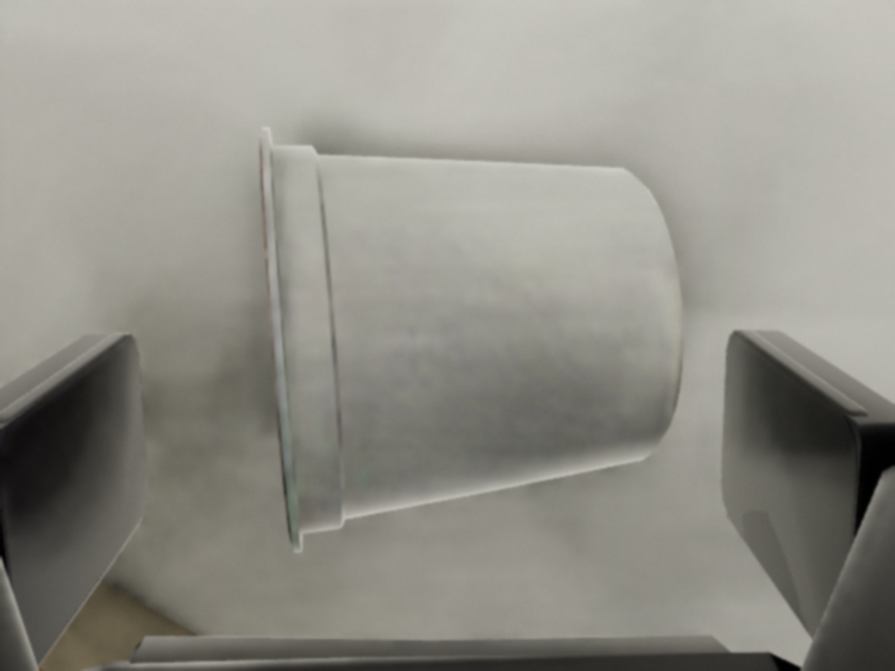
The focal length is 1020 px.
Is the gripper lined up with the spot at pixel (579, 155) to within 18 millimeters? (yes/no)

No

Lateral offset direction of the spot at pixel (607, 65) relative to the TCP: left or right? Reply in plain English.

The spot at pixel (607, 65) is positioned to the gripper's right.

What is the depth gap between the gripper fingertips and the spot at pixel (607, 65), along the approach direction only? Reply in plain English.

The approach-axis offset between the TCP and the spot at pixel (607, 65) is 19 millimeters.

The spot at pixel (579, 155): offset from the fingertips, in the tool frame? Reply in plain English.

In the end effector's frame, the offset from the fingertips to the spot at pixel (579, 155) is 19 millimeters right, 29 millimeters up and 22 millimeters forward.

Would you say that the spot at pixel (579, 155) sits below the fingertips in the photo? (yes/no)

No.

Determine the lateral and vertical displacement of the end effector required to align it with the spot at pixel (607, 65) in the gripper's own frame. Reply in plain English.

The sideways and vertical offset from the gripper's axis to the spot at pixel (607, 65) is 22 millimeters right and 41 millimeters up.

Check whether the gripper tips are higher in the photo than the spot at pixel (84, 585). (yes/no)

Yes.

